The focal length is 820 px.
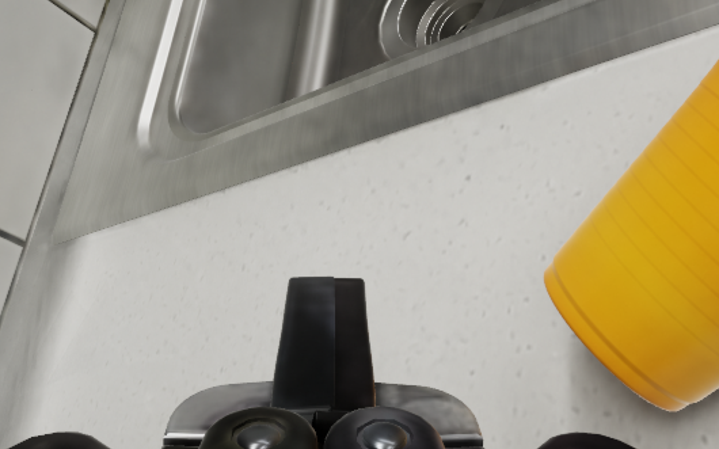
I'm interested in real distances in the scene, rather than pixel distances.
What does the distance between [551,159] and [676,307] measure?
0.128 m

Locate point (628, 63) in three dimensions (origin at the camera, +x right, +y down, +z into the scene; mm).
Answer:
(110, -66, 339)

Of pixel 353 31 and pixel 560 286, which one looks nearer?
pixel 560 286

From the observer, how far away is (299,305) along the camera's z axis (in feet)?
0.376

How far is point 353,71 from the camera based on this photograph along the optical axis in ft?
2.181

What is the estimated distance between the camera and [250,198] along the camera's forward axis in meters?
0.458

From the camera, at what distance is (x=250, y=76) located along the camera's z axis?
2.073ft

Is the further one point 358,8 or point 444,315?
point 358,8

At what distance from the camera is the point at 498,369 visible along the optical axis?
0.316m

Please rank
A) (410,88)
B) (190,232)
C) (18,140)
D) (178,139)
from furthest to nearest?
(18,140) → (178,139) → (190,232) → (410,88)

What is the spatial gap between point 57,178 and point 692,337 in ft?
1.677

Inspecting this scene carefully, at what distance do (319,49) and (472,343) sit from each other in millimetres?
423

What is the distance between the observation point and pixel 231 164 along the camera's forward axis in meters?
0.477

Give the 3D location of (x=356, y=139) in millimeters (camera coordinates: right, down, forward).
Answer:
(-2, -44, 422)

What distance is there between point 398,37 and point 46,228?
0.306 metres

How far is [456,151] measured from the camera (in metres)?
0.377

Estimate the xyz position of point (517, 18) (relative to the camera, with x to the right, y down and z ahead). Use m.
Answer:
(0.076, -0.099, 0.394)

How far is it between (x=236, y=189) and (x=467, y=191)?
0.523ft

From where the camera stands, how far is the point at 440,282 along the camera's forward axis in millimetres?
351

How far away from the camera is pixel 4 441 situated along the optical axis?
1.659 ft

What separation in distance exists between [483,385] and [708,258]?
120mm

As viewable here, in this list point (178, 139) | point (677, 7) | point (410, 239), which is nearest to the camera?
point (677, 7)

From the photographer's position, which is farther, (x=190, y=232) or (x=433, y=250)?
(x=190, y=232)
